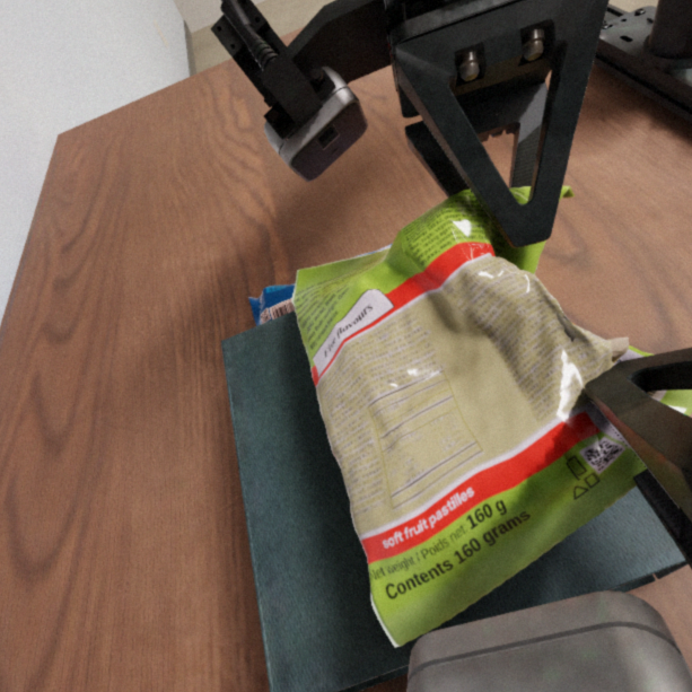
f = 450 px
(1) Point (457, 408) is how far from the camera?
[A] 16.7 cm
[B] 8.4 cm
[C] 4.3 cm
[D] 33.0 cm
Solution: A
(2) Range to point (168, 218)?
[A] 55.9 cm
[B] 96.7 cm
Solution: A
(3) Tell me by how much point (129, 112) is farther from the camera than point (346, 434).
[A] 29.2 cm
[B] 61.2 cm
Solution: B
